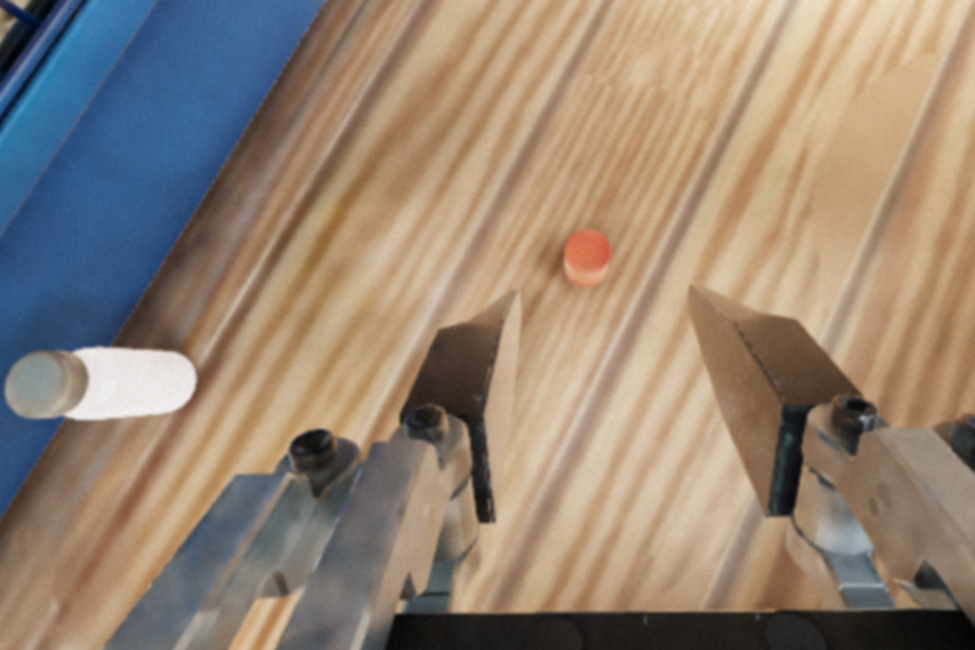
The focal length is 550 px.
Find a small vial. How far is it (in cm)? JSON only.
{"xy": [55, 386], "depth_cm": 15.8}
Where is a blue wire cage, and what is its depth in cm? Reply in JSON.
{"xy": [161, 73], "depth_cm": 17.5}
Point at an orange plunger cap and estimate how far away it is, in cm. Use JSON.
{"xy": [596, 263], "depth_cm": 18.8}
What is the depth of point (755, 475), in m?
0.088
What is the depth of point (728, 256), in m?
0.212
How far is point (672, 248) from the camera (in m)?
0.213
